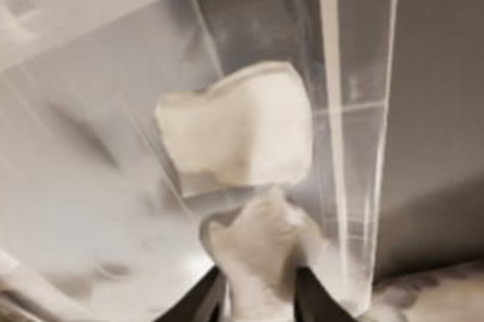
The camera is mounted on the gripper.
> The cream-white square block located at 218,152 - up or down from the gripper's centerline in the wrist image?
up
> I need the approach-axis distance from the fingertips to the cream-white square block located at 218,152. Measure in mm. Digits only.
30
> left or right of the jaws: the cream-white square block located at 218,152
left
